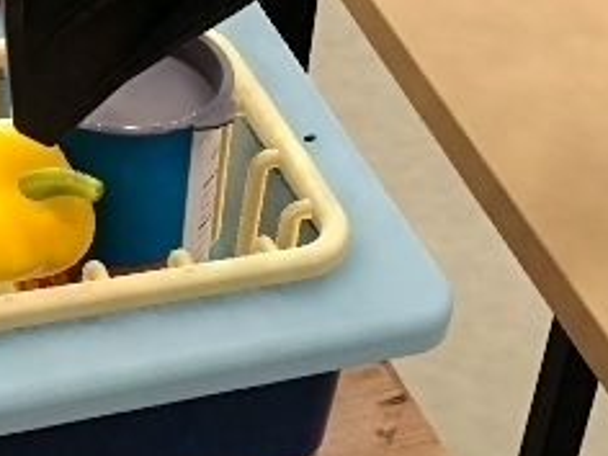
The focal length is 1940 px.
1. what is distance of the spot at (222, 186) to the camera
1. 63.0 cm
2. 122.0 cm
3. 32.5 cm
1.
2. Out of the spot at (519, 6) and the spot at (302, 261), which is closer in?
1. the spot at (519, 6)
2. the spot at (302, 261)
2.
3. Tell me how far into the scene the spot at (560, 305) sits, measured from the camera.
1. 76.3 cm
2. 115.2 cm
1.
4. How far from the camera would you say the spot at (475, 145) is?
1. 54.3 cm
2. 82.0 cm
3. 36.0 cm
2.
5. The spot at (99, 81): more than 20 cm from the lens or not?
1. No
2. Yes
2.
6. camera to the spot at (37, 21) distance pls
1. 30.3 cm
2. 46.5 cm
2.
7. How far is the spot at (560, 305) away from the spot at (302, 261)?
1. 23.6 cm
2. 46.0 cm
3. 6.3 cm
4. 12.2 cm
1.
